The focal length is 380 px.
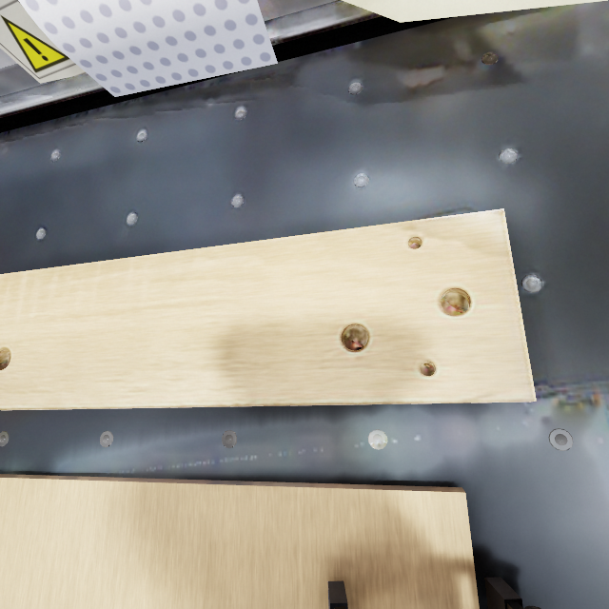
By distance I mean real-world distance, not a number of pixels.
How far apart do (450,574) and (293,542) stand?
70 millimetres

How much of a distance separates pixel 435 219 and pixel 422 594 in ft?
0.557

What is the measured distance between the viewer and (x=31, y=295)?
0.823 feet

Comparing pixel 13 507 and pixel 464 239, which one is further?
pixel 13 507

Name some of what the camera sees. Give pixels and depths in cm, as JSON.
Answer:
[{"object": "drilled light wood panel", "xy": [387, 311], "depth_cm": 18.7}]

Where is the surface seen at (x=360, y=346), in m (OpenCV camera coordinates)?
(0.028, 0.021, 0.194)

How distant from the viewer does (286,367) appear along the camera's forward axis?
193 mm

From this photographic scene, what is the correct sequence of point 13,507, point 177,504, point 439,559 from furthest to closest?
point 13,507 → point 177,504 → point 439,559

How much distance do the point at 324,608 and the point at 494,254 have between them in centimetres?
17.9

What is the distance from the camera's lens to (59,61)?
0.255m

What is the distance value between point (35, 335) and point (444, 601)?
26.3 centimetres

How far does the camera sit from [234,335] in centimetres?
20.5

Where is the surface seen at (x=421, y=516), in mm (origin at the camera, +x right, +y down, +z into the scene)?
(52, 95, 172)

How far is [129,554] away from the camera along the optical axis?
7.96 inches

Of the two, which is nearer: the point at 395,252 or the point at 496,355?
the point at 496,355

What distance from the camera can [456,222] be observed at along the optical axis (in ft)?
0.621

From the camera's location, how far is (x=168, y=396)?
0.206m

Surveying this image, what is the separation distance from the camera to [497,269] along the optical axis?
0.586ft
